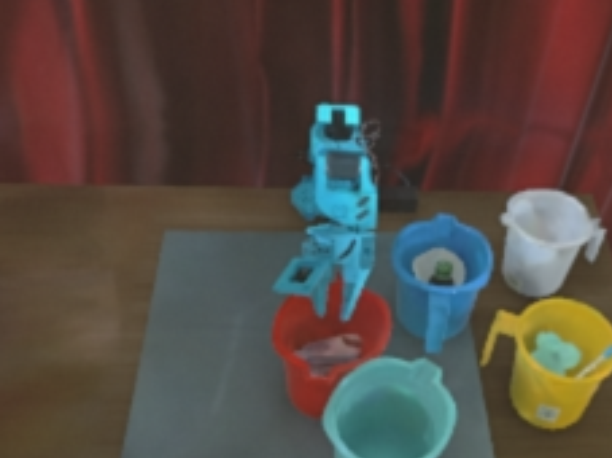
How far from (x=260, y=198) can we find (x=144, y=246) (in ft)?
0.58

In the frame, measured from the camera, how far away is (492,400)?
0.93 meters

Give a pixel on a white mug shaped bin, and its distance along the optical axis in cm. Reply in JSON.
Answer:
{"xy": [540, 270], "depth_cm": 99.8}

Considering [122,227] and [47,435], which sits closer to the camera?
[47,435]

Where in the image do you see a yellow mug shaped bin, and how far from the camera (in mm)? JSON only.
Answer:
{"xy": [532, 381], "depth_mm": 844}

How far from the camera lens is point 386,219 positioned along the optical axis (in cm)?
117.0

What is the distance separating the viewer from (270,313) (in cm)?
103.3

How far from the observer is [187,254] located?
1113 mm

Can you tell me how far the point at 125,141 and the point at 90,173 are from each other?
90mm

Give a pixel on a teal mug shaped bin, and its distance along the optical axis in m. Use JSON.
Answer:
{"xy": [389, 408], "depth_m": 0.866}

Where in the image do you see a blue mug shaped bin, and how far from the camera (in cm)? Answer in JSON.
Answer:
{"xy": [456, 303], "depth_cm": 92.9}

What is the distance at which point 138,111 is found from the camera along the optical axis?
1488 mm

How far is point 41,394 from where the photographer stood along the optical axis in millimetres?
956

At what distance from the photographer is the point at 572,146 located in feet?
4.81

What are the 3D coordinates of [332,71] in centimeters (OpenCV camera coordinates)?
(5.4, -28.2, 139.2)

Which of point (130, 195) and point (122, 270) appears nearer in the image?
point (122, 270)

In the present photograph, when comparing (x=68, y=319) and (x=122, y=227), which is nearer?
(x=68, y=319)

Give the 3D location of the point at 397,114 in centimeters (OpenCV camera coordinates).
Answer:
(17.7, -21.9, 145.5)

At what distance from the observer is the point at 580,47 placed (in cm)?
133.0

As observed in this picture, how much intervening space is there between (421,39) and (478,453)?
0.75m

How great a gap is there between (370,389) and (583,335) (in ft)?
0.90
